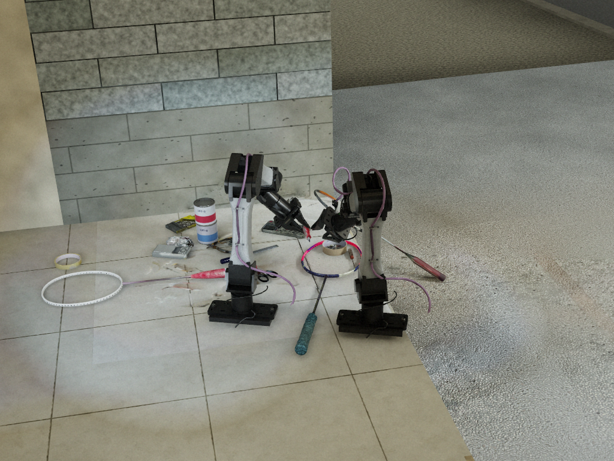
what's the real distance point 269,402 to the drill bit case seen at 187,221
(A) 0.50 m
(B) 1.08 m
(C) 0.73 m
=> (B)
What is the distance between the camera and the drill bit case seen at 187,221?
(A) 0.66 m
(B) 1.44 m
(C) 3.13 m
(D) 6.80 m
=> (C)
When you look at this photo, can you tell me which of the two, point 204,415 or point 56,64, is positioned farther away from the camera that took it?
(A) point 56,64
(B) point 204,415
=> (A)
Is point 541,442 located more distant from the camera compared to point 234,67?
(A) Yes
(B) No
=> (B)
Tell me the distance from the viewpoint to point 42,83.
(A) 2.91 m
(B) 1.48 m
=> (A)
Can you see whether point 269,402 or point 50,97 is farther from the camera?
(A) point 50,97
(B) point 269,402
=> (A)
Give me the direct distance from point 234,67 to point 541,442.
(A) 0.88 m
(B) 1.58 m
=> (B)
